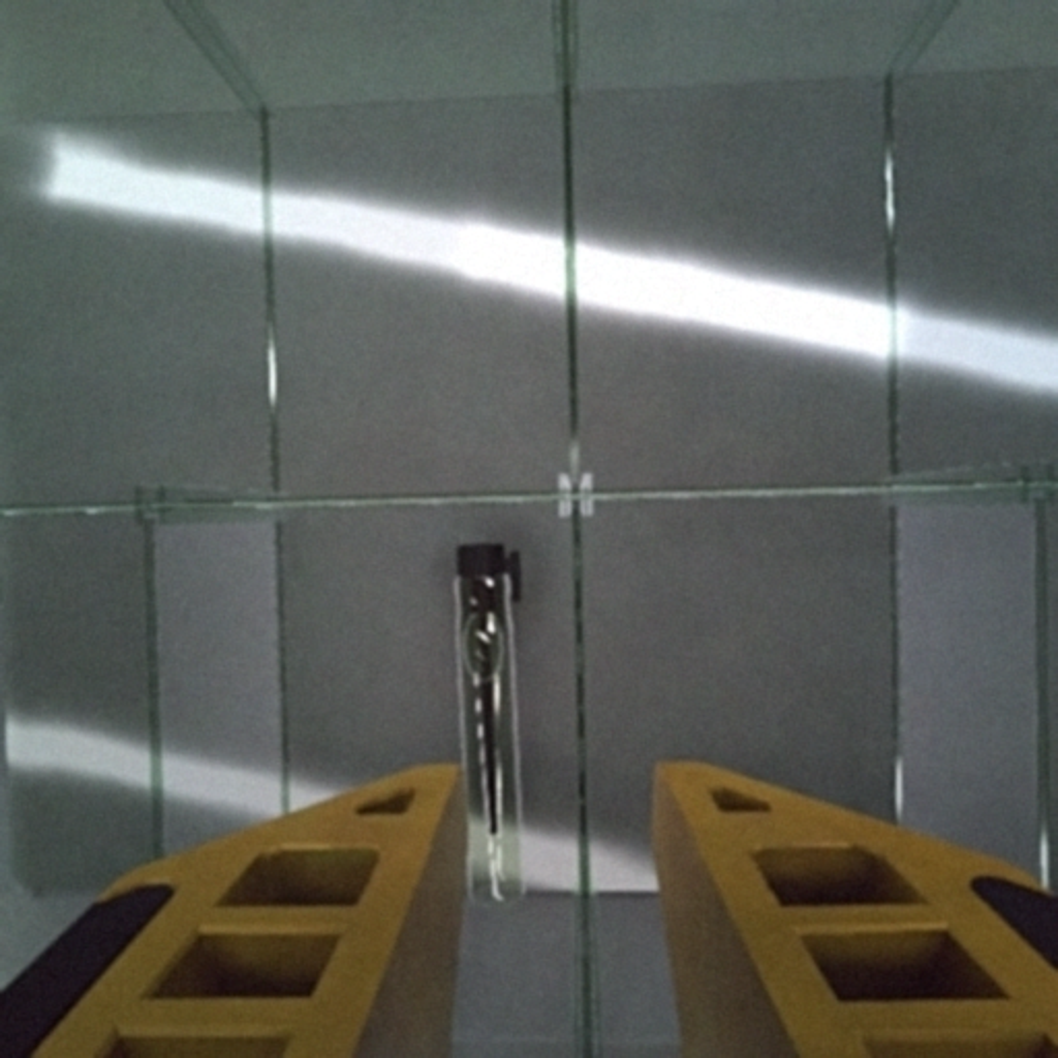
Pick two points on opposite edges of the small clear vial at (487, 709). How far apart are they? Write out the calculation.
Physical size: about 4.7 cm
Endpoints: (481, 576), (497, 906)
Apparent size = sqrt((497 - 481)^2 + (906 - 576)^2) = 330 px
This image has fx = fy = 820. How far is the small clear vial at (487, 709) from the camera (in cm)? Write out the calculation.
Depth = focal length * physical size / apparent size = 820 * 4.7 / 330 = 11.7 cm
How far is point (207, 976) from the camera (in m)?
0.063
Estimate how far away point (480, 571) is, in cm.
11.8
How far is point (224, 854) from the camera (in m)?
0.072
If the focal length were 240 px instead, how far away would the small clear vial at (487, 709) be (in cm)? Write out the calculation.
Depth = focal length * physical size / apparent size = 240 * 4.7 / 330 = 3.4 cm
